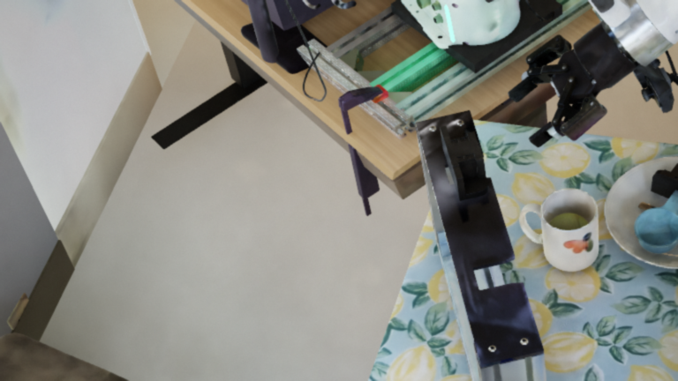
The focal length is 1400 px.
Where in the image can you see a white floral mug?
[569,258]

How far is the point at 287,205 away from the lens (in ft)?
10.78

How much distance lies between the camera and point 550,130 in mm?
1823

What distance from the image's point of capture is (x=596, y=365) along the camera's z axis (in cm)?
198.1

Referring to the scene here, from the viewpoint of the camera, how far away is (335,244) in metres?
3.18

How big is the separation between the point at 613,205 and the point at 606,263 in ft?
0.32

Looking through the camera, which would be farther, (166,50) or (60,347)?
(166,50)

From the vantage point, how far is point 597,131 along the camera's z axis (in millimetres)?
3282

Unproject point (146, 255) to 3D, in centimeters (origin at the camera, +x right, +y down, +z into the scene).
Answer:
(-44.7, 15.0, 325.3)

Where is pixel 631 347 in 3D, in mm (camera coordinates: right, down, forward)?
(415, 223, 1991)

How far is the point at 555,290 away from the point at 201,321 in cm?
120.8

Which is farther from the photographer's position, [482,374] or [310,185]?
[310,185]

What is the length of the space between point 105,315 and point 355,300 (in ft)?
1.86

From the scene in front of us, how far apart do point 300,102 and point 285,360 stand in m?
0.72

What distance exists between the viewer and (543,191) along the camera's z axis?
2.20m

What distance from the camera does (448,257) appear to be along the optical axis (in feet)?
6.87

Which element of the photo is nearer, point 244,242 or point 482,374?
point 482,374

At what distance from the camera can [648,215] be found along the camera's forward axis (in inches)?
82.41
